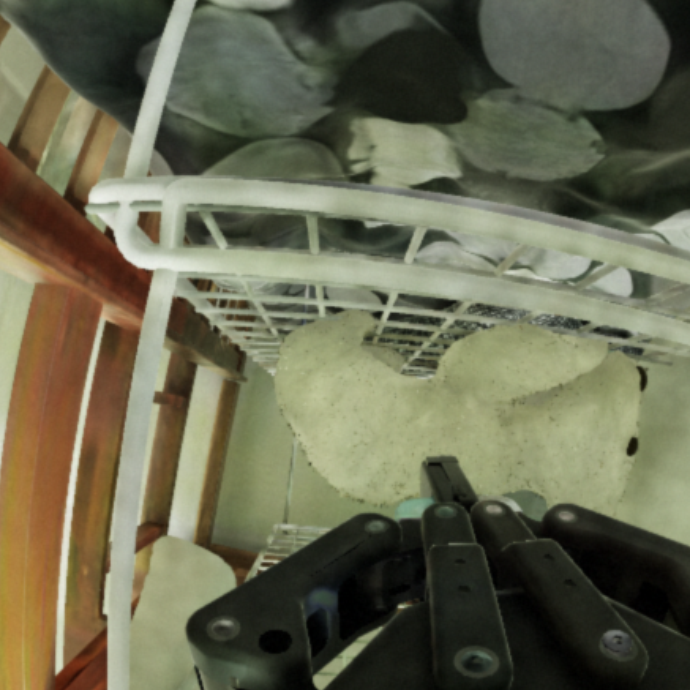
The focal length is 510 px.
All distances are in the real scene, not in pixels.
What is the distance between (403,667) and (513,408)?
17.0 centimetres

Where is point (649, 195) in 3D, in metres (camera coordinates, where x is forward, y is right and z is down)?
(0.324, 0.223, -0.121)

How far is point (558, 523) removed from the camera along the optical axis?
4.38 inches

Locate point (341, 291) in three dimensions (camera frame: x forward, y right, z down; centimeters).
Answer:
(89.5, -0.5, -9.5)

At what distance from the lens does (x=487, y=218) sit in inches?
4.22

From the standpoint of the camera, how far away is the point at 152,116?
0.117m

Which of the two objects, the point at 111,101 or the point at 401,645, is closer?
the point at 401,645

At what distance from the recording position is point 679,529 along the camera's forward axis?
0.174 meters

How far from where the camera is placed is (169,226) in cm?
11.1

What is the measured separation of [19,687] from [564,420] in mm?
528

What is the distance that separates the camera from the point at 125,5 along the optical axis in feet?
0.675

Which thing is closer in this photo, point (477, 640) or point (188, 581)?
point (477, 640)

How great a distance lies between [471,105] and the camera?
279mm

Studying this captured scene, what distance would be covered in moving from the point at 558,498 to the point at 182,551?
0.861ft

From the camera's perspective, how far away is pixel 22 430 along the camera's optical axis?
0.383 metres

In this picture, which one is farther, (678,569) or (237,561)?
(237,561)

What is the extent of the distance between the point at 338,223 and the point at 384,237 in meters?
0.050
